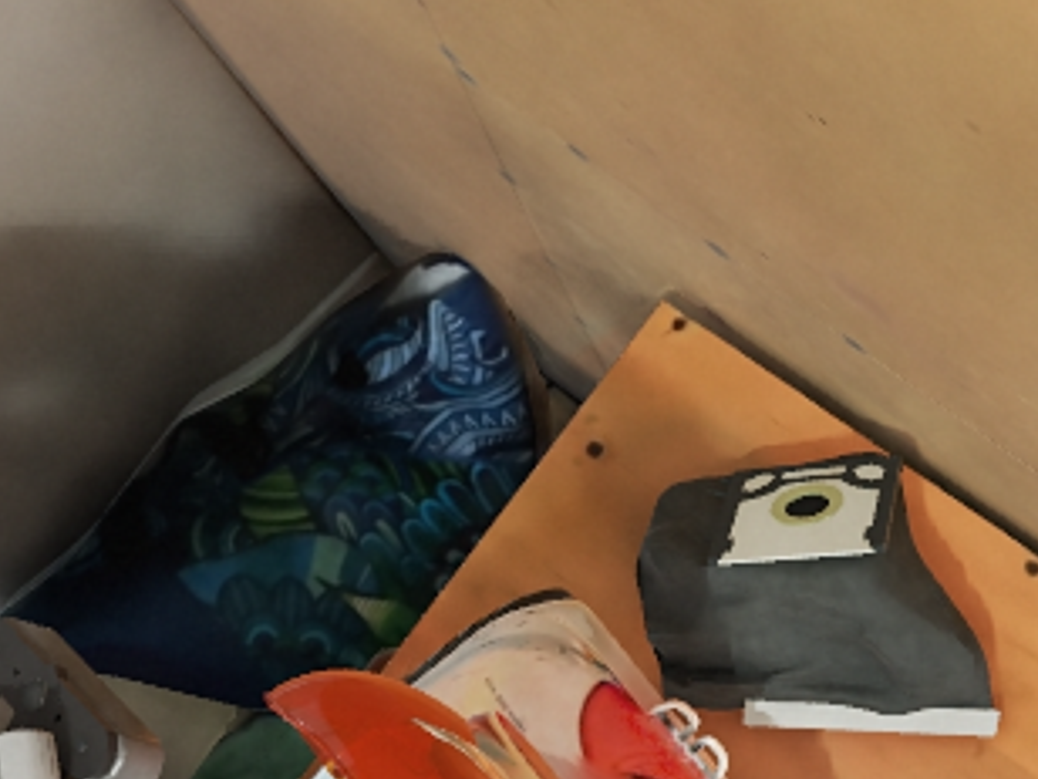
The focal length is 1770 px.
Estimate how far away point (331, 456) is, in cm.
171.6
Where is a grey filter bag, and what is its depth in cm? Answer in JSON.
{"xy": [749, 628], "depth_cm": 98.2}
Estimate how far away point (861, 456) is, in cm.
103.3
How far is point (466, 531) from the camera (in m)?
1.765
